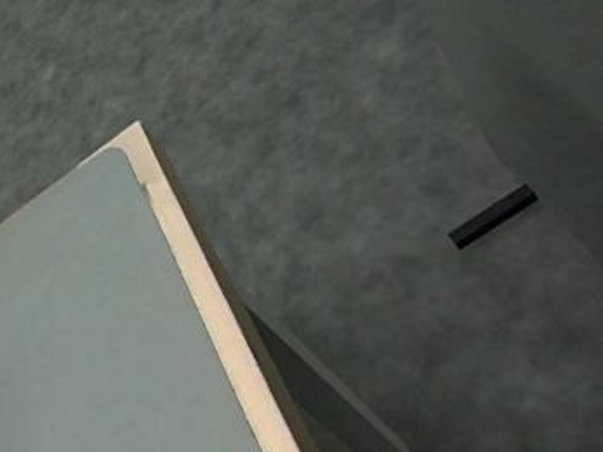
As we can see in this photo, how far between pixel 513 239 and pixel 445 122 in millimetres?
286

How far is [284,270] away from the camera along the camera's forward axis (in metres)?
1.66

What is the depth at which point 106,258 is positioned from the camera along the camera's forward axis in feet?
2.42

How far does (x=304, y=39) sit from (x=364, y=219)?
0.52 m

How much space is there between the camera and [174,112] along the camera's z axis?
2036mm

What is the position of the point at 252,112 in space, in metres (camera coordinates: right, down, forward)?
(-0.111, -0.248, 1.920)

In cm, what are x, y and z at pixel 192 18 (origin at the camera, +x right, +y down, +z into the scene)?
(-27.8, -52.5, 219.4)

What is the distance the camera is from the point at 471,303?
147.6 centimetres

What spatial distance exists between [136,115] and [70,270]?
1392mm

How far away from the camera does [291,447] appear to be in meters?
0.58

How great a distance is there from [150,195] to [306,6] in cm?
135.4

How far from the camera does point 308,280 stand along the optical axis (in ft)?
5.34

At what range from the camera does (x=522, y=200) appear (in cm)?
150.9

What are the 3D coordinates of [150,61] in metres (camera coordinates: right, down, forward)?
(-0.382, -0.417, 2.180)

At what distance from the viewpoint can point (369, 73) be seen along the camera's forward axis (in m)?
1.83

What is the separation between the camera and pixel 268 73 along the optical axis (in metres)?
1.96

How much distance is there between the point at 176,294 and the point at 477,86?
2.564 ft

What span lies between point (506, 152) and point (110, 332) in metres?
0.94
